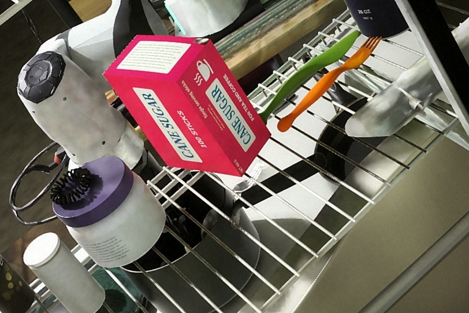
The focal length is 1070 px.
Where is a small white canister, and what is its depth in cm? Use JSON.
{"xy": [90, 294], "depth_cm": 110.9}
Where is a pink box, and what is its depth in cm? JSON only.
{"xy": [213, 136], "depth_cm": 114.3}
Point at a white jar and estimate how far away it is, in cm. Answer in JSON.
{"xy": [146, 220], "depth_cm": 114.2}
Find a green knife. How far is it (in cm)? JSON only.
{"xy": [327, 54], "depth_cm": 126.9}
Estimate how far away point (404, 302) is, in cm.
138.9
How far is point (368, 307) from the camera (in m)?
1.377
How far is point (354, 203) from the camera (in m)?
1.332
